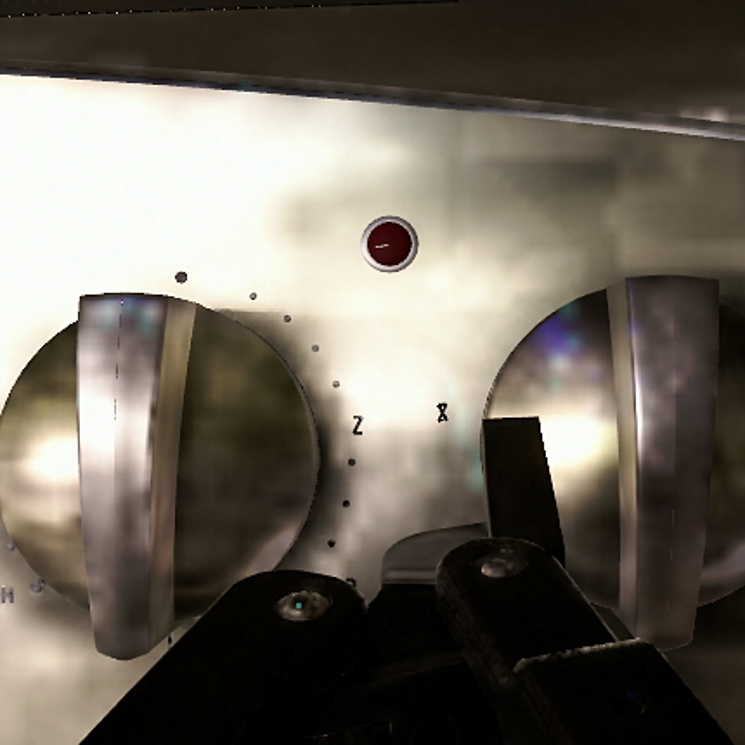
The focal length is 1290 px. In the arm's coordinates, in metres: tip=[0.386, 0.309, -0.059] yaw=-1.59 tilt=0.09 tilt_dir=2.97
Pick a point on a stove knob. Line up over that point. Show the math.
Stove knob: pixel (94, 461)
Going straight down, the gripper lands at: (672, 454)
Offset right in the picture ≈ -0.080 m
Offset up in the picture ≈ 0.000 m
Picture right, in the arm's axes = (cos(yaw), sin(yaw)) = (cos(-1.59), sin(-1.59)) = (-0.019, -1.000)
Picture up, in the arm's axes = (-sin(yaw), cos(yaw)) = (1.000, -0.019)
Move = offset right · picture right + offset up · picture up = -0.080 · (-0.019, -1.000) + 0.000 · (1.000, -0.019) = (0.002, 0.080) m
Goal = tip + move = (0.386, 0.309) + (0.002, 0.080) = (0.388, 0.389) m
Length of the move = √(0.002² + 0.080²) = 0.080 m
Lined up before moving (within 0.02 m)? 0.080 ≥ 0.02, so no
